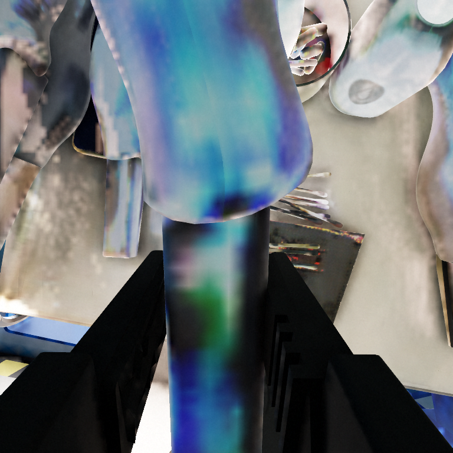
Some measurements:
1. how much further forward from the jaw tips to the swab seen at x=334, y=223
About 138 millimeters
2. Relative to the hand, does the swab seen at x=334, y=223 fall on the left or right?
Right
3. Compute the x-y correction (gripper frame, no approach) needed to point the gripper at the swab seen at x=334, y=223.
Right: 92 millimeters / down: 31 millimeters
